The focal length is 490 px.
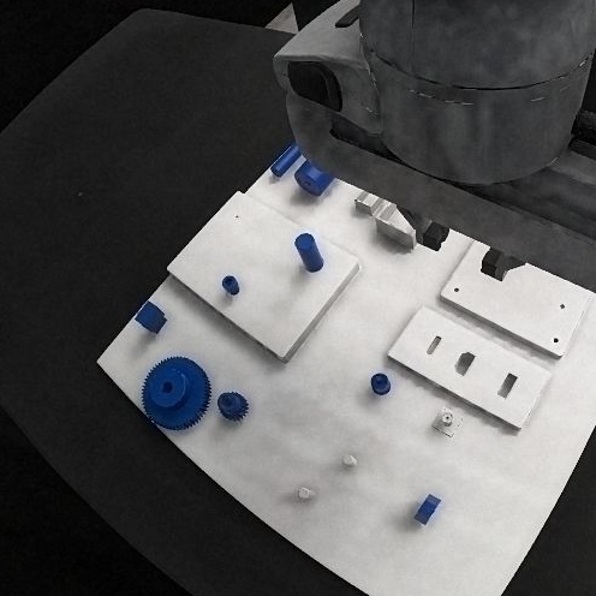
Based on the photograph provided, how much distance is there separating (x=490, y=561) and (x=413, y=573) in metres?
0.053

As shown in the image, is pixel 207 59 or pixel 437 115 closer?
pixel 437 115

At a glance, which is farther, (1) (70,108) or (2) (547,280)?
(1) (70,108)

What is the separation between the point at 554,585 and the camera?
27.8cm

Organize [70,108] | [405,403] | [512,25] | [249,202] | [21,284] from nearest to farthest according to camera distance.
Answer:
[512,25]
[405,403]
[249,202]
[21,284]
[70,108]

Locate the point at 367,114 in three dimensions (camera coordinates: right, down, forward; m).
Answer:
(0.025, -0.069, 0.174)

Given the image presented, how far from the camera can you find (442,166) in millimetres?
164

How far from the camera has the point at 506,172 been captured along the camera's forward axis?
15.8 cm

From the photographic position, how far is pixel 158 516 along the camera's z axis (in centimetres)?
37.5

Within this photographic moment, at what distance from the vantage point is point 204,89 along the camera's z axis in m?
0.604

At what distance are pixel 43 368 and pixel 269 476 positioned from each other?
26.4 cm

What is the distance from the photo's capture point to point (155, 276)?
1.578ft

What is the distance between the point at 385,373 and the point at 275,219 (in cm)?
17.4

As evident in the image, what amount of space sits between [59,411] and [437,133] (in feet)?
1.429

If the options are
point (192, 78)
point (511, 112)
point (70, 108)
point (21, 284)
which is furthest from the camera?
point (70, 108)

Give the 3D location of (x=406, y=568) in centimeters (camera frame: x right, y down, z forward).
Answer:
(6.5, 19.4, 30.9)

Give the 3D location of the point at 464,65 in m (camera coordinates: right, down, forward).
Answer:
(0.046, -0.066, 0.123)

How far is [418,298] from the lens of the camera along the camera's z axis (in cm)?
39.7

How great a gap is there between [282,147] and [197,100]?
0.165 metres

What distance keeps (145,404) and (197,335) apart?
76mm

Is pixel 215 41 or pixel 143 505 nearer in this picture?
pixel 143 505

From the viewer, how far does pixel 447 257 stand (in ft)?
1.332

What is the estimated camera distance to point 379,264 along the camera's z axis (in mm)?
420
